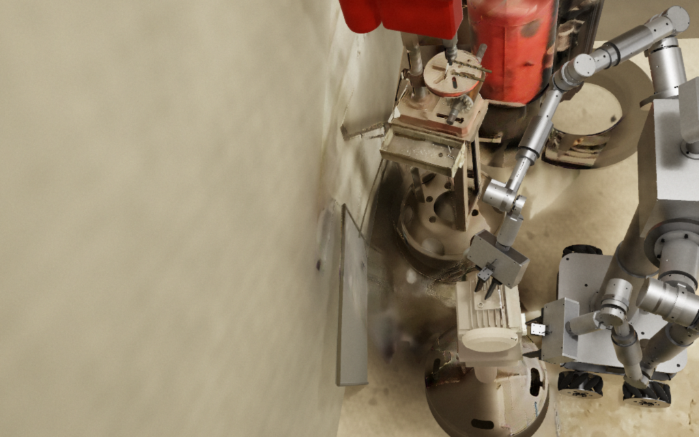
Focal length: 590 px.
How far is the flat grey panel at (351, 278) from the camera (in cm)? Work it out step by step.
Real size ≈ 75.2 cm
Opposite edges: (351, 215), (351, 385)
Apparent size = 385 - 215 = 170 px
Distance = focal length × real size / apparent size = 590 × 75.2 / 170 = 261.0 cm
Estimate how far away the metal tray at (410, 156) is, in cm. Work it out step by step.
Real size ≈ 32.2 cm
Opposite edges: (384, 139), (464, 161)
Apparent size = √((464 - 384)² + (161 - 139)²) = 83 px
Distance = focal length × real size / apparent size = 590 × 32.2 / 83 = 228.9 cm
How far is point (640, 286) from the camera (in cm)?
205.2
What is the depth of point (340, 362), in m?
2.203
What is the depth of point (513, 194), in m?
1.451
